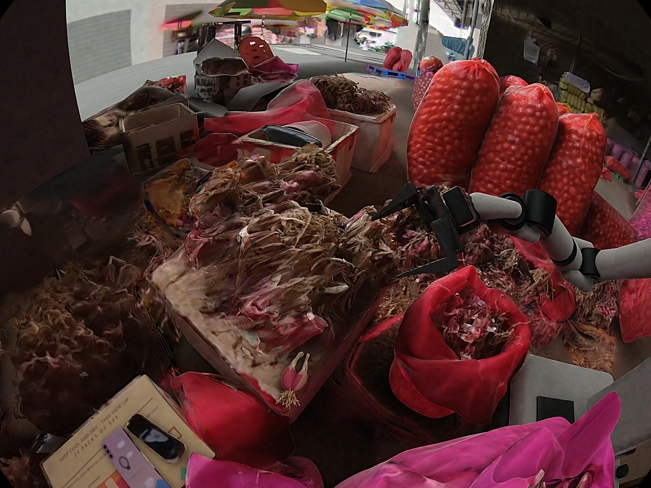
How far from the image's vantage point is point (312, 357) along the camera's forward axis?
1.391 feet

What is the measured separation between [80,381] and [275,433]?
0.446 m

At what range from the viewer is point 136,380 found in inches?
17.28

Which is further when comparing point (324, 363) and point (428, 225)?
point (324, 363)

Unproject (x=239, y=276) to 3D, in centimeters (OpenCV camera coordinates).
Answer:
(-14.6, 5.5, 44.3)

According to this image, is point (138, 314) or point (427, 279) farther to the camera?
point (427, 279)

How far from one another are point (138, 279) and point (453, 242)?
742mm

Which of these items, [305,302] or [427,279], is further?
[427,279]

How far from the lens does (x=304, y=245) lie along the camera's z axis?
0.389m

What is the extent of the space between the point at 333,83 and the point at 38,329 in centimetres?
164.8

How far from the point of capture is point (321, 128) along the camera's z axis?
1175 mm

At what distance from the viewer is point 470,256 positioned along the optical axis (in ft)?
3.262

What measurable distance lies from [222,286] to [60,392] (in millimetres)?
483

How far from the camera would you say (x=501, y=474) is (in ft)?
0.526

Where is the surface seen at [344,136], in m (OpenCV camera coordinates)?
(0.083, -0.468, 1.122)

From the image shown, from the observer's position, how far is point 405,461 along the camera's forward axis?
23.7cm

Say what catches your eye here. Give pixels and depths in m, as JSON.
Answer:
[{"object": "red waste bag", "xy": [474, 387], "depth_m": 0.414}]

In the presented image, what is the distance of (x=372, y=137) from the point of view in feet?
4.383
